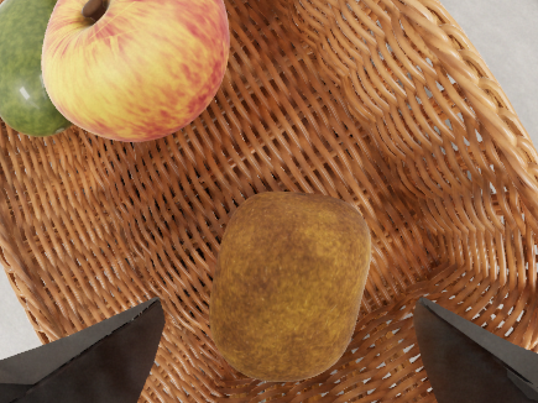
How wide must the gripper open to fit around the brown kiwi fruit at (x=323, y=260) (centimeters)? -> 4.9 cm
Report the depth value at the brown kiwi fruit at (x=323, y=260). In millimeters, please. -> 84 mm
